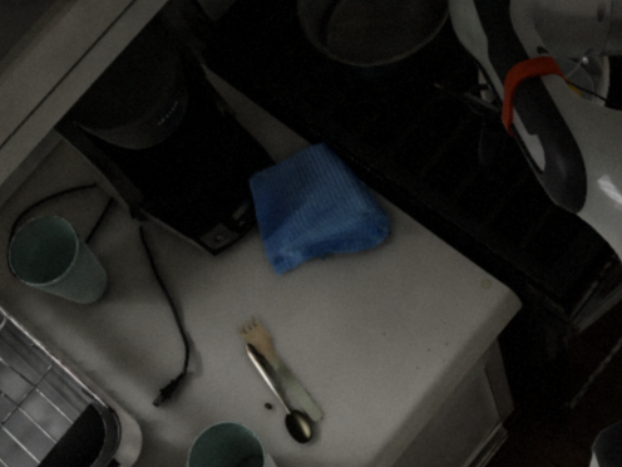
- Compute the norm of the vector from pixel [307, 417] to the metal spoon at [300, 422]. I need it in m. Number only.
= 0.01
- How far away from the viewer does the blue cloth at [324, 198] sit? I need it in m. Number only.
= 1.48
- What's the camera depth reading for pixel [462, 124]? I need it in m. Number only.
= 1.45
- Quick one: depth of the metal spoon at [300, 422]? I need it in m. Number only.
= 1.40
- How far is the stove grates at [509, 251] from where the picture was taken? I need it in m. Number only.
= 1.39
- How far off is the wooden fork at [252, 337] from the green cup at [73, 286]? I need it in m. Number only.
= 0.23
